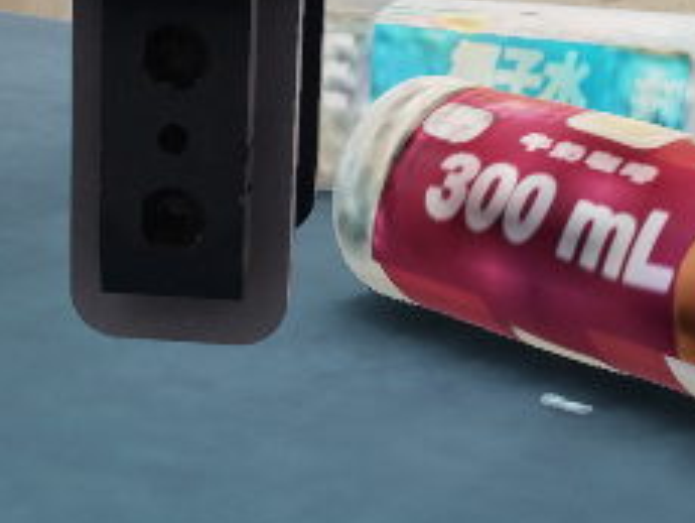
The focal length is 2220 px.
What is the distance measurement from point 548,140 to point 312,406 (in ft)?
0.267

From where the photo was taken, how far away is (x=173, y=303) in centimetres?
22.3

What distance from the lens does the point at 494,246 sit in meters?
0.501

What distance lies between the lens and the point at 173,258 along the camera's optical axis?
21.4cm

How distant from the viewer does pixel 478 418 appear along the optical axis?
0.477 m

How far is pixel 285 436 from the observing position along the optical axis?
46.1 cm

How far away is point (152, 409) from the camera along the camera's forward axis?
18.60 inches

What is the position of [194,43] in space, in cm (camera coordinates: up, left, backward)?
(2.1, 1.4, -20.9)

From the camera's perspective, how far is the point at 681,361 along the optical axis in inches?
18.56

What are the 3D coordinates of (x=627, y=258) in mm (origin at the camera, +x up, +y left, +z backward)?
(1, -59, -475)

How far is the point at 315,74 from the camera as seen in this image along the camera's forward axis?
256mm

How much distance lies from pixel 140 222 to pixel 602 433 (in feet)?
0.890

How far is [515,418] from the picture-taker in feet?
1.570

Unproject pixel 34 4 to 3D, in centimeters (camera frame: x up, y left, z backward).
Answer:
(12.0, 14.6, -102.9)
